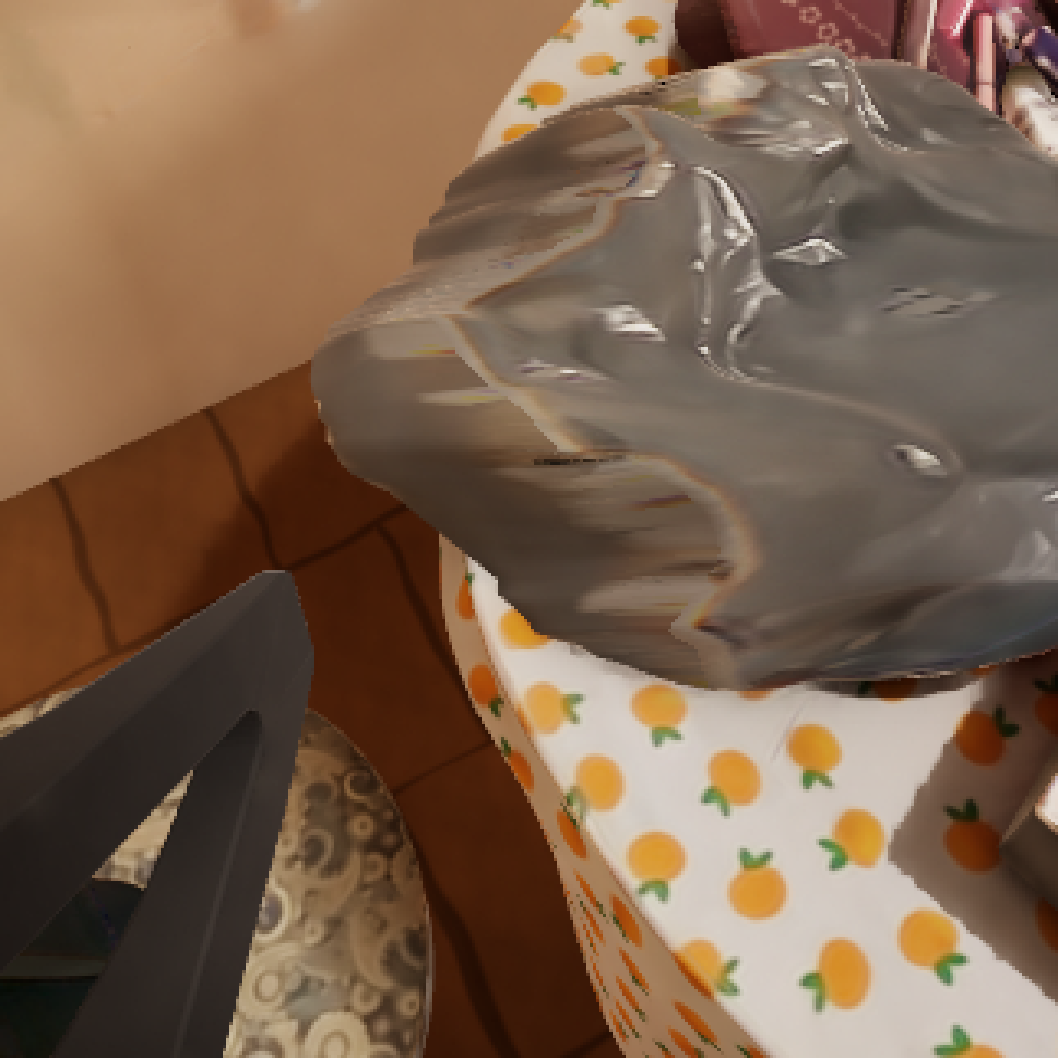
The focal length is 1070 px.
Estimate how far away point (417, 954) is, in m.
0.64
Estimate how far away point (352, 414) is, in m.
0.42
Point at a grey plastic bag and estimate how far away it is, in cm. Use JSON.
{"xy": [902, 456], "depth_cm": 31.4}
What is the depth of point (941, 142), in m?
0.44
